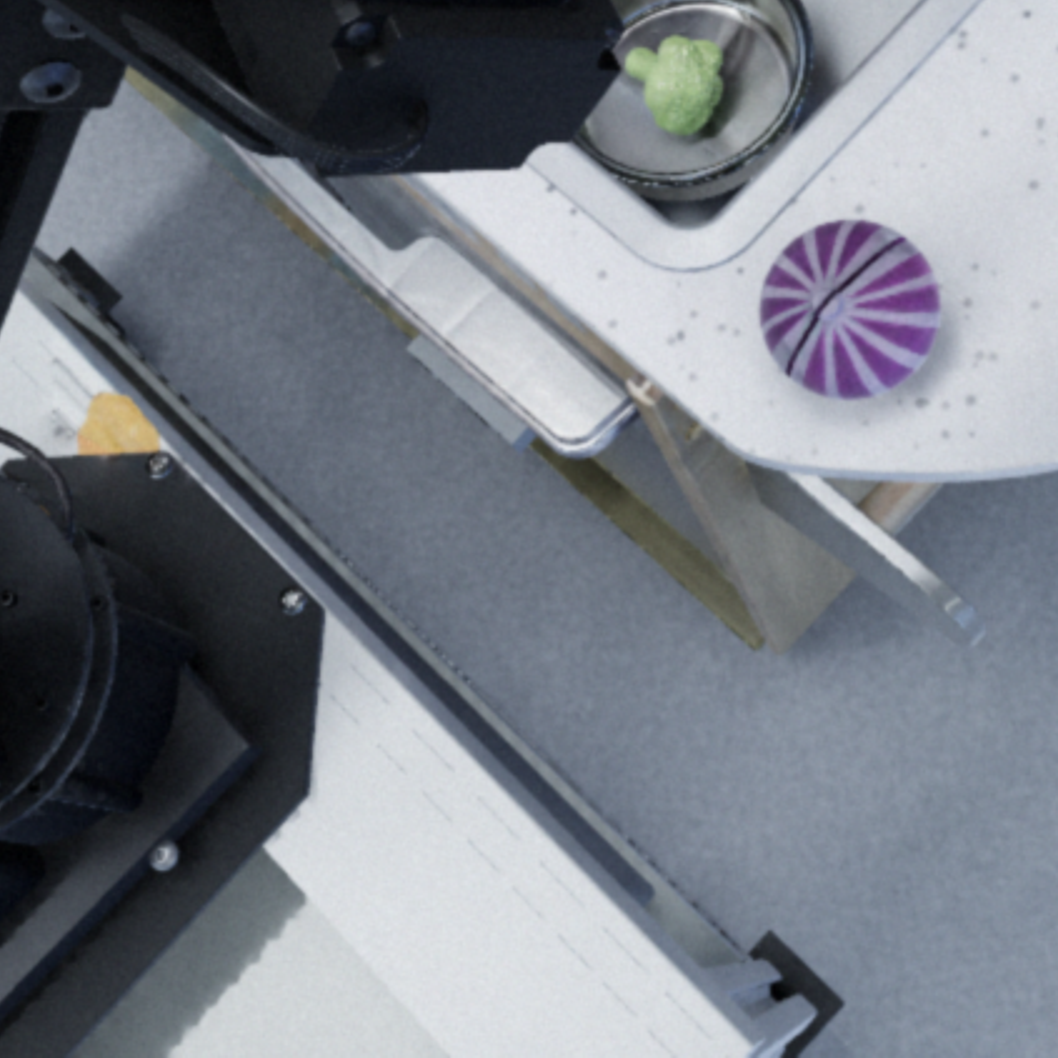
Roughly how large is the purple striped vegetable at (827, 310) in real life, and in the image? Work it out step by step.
True size ≈ 5.5 cm
Edges: (757, 310), (940, 310)
Size in pixels = 940 − 757 = 183 px
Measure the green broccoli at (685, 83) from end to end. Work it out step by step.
True size ≈ 3.4 cm
Edges: (662, 41), (707, 122)
Size in pixels = √((707 − 662)² + (122 − 41)²) = 93 px
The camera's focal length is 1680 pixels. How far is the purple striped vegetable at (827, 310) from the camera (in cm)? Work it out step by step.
Depth = focal length × true size ÷ size in pixels = 1680 × 5.5 ÷ 183 = 50.5 cm
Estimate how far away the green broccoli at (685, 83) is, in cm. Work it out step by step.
Depth = focal length × true size ÷ size in pixels = 1680 × 3.4 ÷ 93 = 61.4 cm
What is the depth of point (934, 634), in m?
1.057
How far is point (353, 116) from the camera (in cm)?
22.3
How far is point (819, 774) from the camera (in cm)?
104.8
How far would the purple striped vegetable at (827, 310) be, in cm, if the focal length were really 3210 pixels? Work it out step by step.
Depth = focal length × true size ÷ size in pixels = 3210 × 5.5 ÷ 183 = 96.5 cm
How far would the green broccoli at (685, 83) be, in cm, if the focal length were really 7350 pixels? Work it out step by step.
Depth = focal length × true size ÷ size in pixels = 7350 × 3.4 ÷ 93 = 268.7 cm
